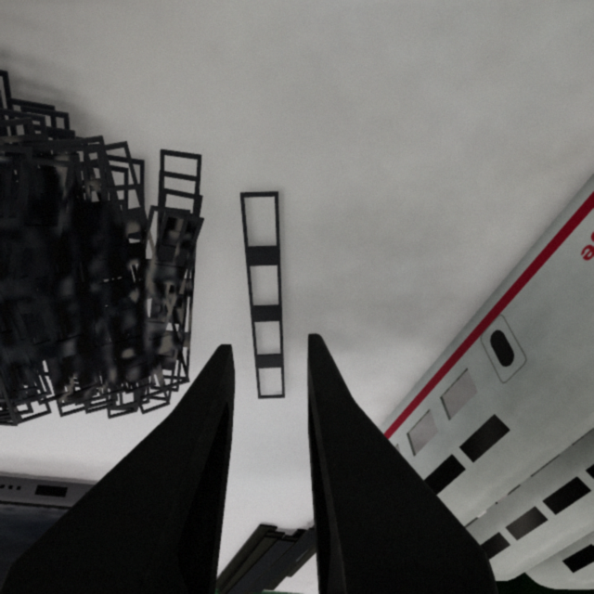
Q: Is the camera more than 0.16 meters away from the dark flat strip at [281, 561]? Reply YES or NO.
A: YES.
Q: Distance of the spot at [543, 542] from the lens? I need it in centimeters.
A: Approx. 19.3 centimeters.
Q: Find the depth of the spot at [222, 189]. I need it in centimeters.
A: Approx. 13.1 centimeters.
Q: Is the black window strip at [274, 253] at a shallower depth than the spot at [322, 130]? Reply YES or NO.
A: NO.
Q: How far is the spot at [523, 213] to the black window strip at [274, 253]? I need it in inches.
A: Approx. 2.6 inches.
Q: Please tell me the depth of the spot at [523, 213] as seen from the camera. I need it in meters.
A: Approx. 0.140 meters.
